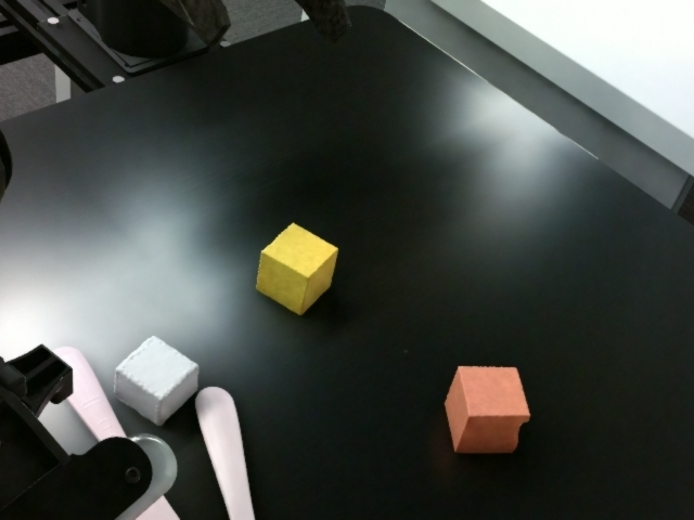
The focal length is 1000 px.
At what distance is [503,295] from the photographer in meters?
0.671

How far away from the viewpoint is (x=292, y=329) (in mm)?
618

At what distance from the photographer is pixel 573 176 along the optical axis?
78.0 centimetres

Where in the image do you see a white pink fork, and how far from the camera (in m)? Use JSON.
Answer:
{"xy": [232, 478], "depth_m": 0.524}

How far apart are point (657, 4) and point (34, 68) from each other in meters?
1.372

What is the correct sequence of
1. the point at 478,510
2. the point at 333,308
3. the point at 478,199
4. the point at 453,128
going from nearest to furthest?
the point at 478,510, the point at 333,308, the point at 478,199, the point at 453,128

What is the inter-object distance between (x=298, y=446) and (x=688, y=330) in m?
0.288

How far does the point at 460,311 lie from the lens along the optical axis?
654mm

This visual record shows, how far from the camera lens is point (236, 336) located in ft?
1.990

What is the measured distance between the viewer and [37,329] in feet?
1.917

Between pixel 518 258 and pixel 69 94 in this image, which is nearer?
pixel 518 258

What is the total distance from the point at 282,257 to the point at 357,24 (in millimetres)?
348

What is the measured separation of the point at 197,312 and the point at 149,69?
0.261 meters

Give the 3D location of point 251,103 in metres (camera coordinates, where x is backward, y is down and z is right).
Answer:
(-0.778, -0.121, -0.074)

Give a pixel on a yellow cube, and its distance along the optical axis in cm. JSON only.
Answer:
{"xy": [284, 265], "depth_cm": 60.8}

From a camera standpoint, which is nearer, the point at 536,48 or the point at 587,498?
the point at 587,498

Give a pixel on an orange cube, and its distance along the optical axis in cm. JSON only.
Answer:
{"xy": [492, 418], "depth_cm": 55.2}

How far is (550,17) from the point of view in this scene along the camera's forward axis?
2.974 feet

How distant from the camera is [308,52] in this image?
842 mm

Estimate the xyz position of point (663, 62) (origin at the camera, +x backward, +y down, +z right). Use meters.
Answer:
(-0.883, -0.173, 0.277)

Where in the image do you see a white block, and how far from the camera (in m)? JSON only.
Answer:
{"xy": [154, 368], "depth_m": 0.546}
